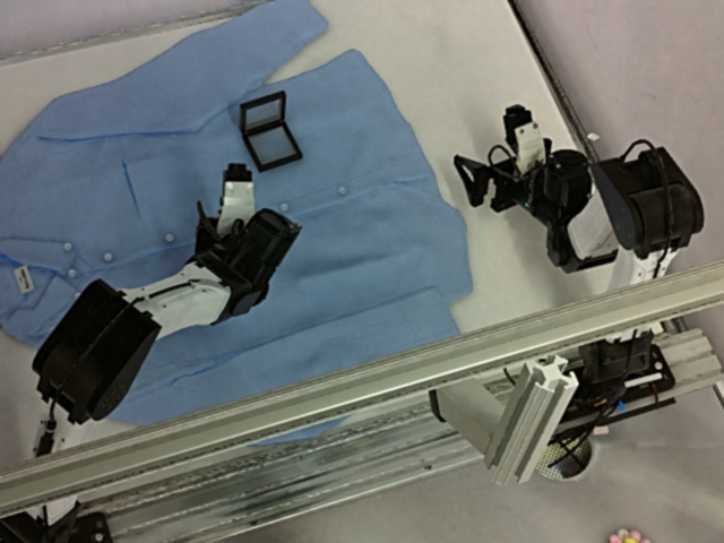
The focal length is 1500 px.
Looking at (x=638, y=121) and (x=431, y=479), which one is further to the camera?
(x=638, y=121)

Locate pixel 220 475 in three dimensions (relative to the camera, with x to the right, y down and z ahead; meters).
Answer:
(-0.187, 0.269, 1.974)

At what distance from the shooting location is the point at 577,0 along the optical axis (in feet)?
7.449

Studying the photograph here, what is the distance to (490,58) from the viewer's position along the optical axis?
2.356 m

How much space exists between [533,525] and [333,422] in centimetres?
30.0

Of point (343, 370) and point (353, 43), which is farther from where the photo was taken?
point (353, 43)

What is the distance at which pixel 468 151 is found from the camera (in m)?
2.267

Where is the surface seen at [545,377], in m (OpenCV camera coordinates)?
(0.131, 0.076, 1.068)

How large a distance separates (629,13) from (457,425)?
1.019 m

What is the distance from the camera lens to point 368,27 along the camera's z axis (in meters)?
2.363

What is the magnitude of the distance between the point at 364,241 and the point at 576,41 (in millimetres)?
478

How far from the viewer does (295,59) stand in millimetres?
2321

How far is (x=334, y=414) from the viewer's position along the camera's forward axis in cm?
103.1

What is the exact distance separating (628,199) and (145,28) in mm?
938

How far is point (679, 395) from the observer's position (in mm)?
2087

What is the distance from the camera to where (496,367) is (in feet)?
3.476

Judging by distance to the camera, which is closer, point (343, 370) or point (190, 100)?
point (343, 370)
